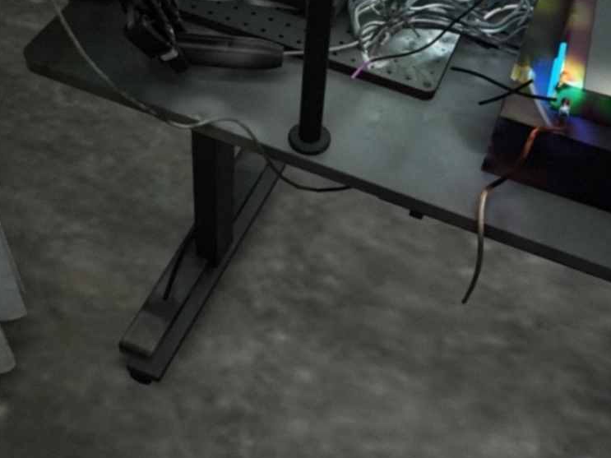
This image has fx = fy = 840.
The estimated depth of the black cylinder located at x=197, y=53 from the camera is 102 cm.
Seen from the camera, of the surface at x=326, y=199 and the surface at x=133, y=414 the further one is the surface at x=326, y=199.
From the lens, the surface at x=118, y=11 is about 114 cm away.
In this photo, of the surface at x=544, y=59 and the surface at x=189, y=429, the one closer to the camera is the surface at x=544, y=59.
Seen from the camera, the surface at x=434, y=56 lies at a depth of 111 cm.
